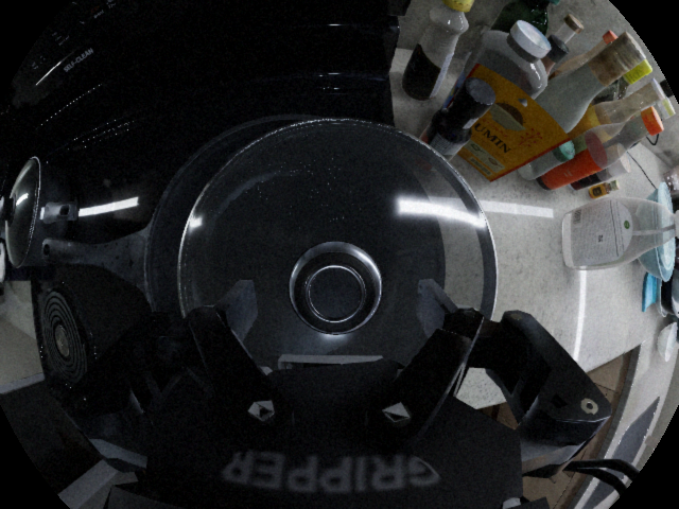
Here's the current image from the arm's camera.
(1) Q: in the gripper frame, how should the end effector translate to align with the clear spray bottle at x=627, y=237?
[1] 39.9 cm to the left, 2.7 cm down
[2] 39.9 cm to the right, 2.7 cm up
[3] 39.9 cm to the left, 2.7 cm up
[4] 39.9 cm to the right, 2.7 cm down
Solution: [2]
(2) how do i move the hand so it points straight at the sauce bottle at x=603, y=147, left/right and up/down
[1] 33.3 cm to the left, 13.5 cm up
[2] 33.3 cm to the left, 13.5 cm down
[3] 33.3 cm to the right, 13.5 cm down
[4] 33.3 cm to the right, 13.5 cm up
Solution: [4]
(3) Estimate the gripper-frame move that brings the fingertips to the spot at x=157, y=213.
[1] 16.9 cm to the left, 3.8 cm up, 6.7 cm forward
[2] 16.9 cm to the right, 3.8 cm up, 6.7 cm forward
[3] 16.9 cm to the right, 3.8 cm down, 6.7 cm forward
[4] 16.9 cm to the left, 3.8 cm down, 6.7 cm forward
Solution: [1]
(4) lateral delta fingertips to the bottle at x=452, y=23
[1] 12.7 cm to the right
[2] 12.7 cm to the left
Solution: [1]
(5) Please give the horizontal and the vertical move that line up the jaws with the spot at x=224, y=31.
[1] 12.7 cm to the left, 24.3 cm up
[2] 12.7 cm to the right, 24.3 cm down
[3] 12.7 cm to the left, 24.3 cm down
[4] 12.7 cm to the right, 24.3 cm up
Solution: [1]
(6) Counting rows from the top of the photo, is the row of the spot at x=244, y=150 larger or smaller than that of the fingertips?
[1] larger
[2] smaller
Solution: [2]
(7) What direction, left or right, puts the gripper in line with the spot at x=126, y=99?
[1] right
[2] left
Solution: [2]
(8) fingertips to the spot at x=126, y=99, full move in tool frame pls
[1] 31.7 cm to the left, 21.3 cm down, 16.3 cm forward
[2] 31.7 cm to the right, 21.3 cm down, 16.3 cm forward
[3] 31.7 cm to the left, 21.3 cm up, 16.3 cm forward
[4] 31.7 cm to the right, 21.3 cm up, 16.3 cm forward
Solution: [3]
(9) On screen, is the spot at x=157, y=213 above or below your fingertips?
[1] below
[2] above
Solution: [2]
